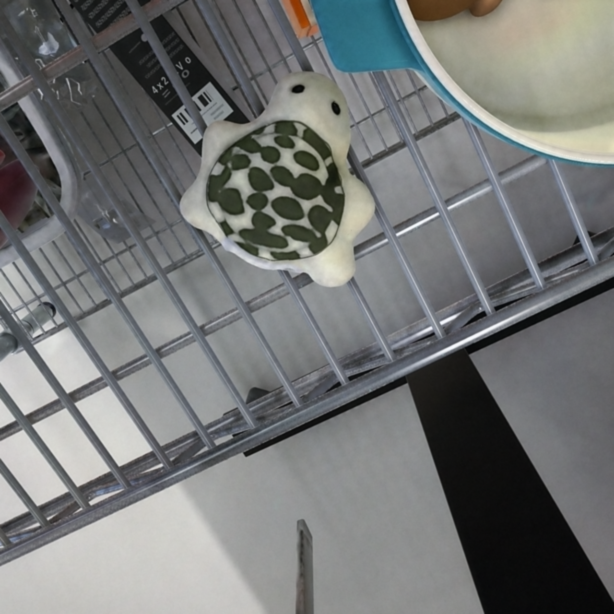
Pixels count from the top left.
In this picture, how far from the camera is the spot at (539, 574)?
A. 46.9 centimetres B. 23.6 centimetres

A

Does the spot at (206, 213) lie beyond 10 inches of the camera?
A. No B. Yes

A

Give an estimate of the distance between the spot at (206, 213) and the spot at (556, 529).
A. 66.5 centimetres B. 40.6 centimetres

B

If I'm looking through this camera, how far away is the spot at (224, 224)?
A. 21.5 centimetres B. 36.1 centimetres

A

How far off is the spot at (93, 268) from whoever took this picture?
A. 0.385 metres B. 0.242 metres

B

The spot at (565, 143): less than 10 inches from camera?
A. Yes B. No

A

